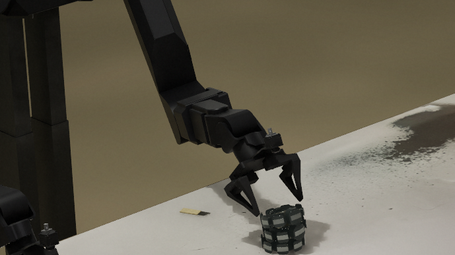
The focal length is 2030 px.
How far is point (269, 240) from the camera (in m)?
3.882
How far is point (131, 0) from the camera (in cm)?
418.5
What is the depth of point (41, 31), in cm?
424.2
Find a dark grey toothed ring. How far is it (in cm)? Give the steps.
Pixel: (294, 218)
Edges: (260, 219), (304, 213)
Apparent size = sqrt((304 - 260)^2 + (219 - 213)^2) = 44 px
Real size: about 8.5 cm
Depth = focal length * real size / apparent size = 2030 * 8.5 / 44 = 392.2 cm
